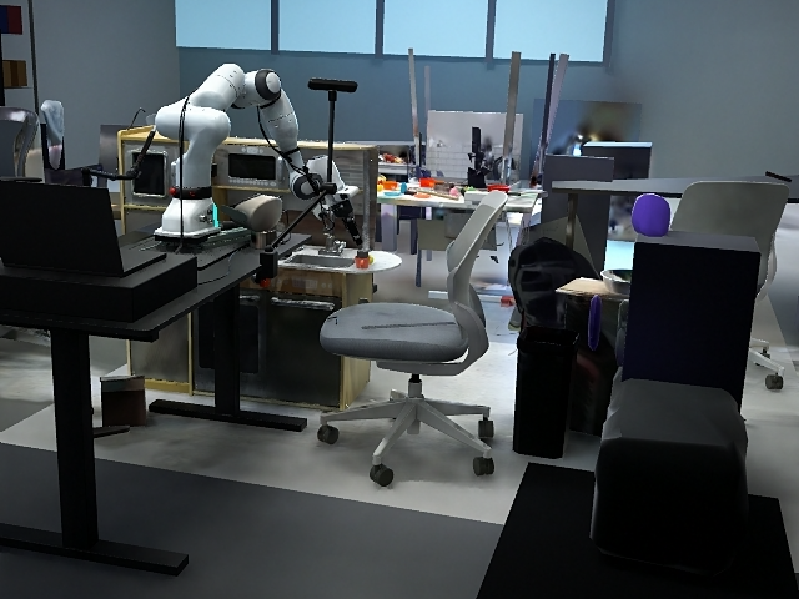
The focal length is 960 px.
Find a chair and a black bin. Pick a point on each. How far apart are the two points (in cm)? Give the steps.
Chair: pixel (401, 346), depth: about 297.3 cm
Black bin: pixel (554, 371), depth: about 321.8 cm
Gap across the image: about 52.6 cm
Depth gap = 321.8 - 297.3 = 24.5 cm
Distance = sqrt(gap across the image^2 + depth gap^2) = sqrt(52.6^2 + 24.5^2) = 58.0 cm
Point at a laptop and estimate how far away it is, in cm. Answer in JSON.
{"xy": [44, 221], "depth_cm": 230.5}
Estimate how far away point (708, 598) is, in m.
2.468
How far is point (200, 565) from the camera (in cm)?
254.0
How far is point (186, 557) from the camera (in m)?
2.516
